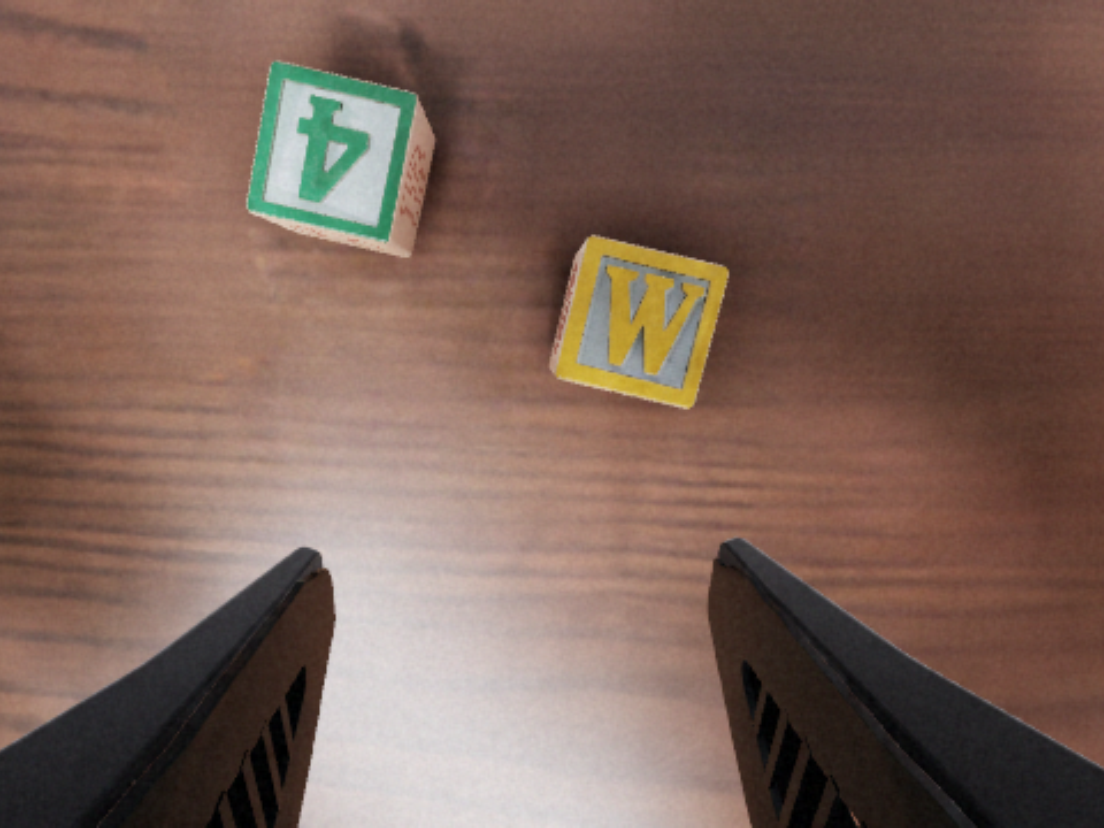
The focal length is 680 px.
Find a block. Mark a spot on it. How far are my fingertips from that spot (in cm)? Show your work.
Where the fingertips would meet: at (510, 586), depth ~ 9.5 cm
Block: at (663, 316), depth ~ 13.6 cm
Forward = object depth - fingertip depth = 13.6 - 9.5 = 4.1 cm
Right of the fingertips ~ 3.1 cm
Down from the fingertips ~ -4.4 cm
Distance = sqrt(forward**2 + right**2 + down**2) = sqrt(4.1**2 + 3.1**2 + (-4.4)**2) = 6.8 cm
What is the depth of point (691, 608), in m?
0.17
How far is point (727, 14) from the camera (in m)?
0.16
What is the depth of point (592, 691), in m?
0.18
